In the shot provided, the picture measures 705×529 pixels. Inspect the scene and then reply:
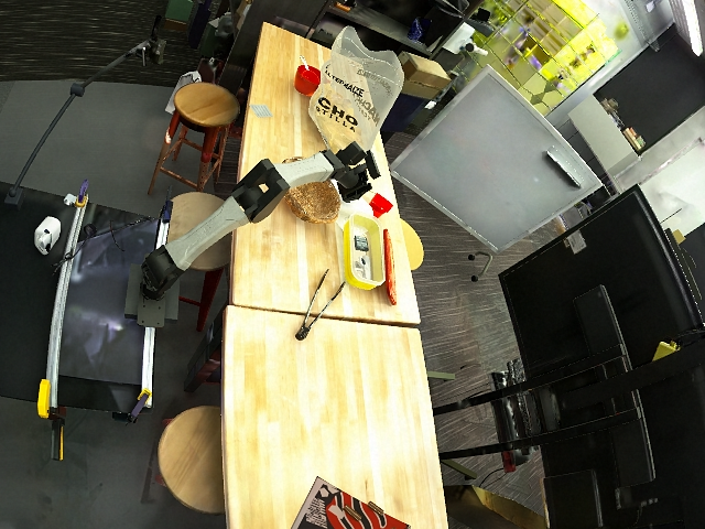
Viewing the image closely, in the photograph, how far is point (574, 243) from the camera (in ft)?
4.788

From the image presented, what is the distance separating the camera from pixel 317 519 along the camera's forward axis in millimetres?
677

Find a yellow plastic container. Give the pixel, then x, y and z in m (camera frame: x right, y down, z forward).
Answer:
(365, 224), at (0.041, -0.129, 1.160)

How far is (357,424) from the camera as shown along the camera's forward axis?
852 millimetres

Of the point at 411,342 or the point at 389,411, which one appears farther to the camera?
the point at 411,342

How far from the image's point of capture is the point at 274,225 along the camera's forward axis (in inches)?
39.64

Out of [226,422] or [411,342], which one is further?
[411,342]

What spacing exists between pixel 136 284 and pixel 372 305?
0.663 metres

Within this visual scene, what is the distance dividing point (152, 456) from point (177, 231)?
99.4 cm

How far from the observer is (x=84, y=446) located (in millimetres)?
1117

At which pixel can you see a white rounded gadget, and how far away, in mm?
(52,234), 735 mm

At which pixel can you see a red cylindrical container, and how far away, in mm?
(301, 85), 1337 mm

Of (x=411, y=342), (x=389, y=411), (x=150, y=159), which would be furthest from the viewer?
(x=150, y=159)

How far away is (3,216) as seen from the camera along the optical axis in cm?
71.0

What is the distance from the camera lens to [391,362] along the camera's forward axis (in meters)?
1.001

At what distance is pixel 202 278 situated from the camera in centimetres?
180.6

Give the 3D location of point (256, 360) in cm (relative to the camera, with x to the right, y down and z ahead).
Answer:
(-22.2, 22.2, 79.8)

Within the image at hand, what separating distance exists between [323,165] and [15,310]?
0.913 metres

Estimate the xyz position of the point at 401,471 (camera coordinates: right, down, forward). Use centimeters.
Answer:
(12.9, 54.4, 84.7)

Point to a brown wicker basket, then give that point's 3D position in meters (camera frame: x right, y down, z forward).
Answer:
[313, 202], at (-0.118, -0.187, 1.079)

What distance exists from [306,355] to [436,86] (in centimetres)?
216.6
